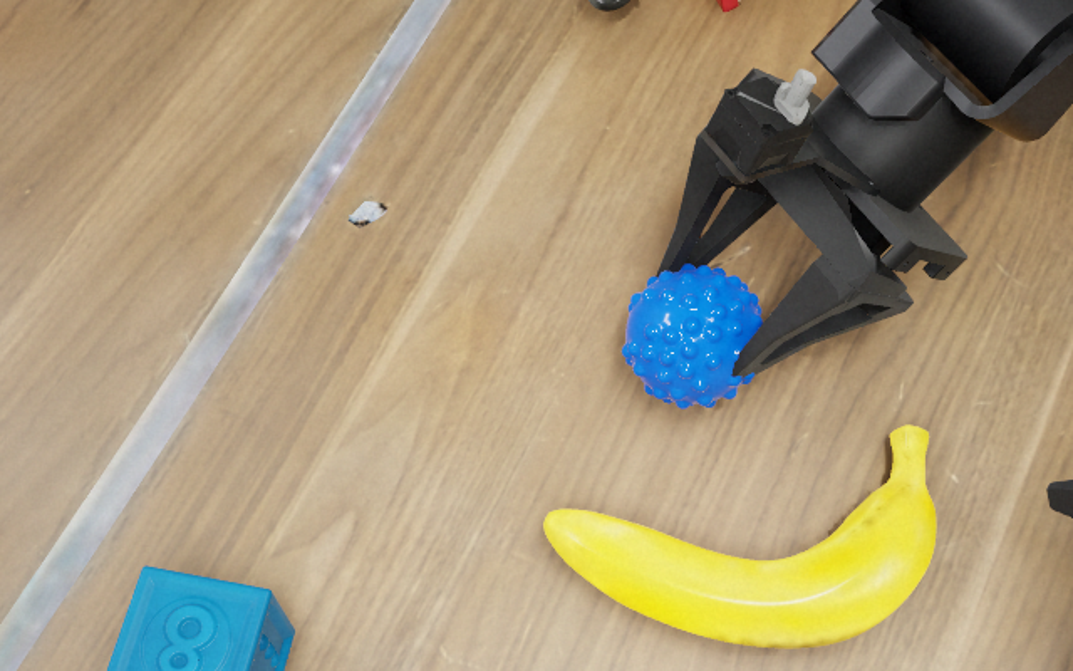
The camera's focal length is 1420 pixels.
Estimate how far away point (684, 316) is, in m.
0.588
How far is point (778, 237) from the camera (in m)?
0.689
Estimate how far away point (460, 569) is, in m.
0.614
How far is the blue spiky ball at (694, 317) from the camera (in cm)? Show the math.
True span ~ 6.2 cm
Endpoints: (681, 409), (703, 265)
Span in the image = sqrt((703 - 681)**2 + (409 - 265)**2) = 146 px
Depth = focal length * true span / span in the image = 1420 * 6.2 / 146 = 60.3 cm
